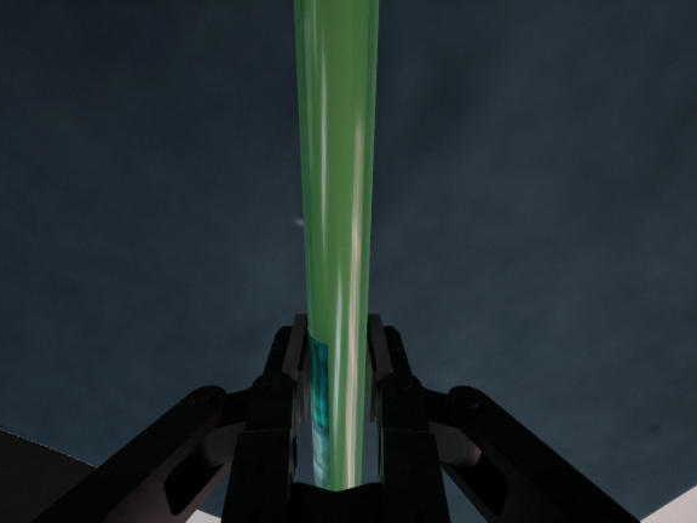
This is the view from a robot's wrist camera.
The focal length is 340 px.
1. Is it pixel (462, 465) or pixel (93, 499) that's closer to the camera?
pixel (93, 499)
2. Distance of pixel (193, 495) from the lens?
8.8 centimeters
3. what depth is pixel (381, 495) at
7.2 centimeters
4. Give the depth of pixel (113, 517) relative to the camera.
6.7 centimeters
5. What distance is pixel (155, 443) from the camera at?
8.0 centimeters
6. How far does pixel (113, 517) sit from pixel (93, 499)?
0.6 centimeters
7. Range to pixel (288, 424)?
8.6 centimeters
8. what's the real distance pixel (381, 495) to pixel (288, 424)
2.8 centimeters
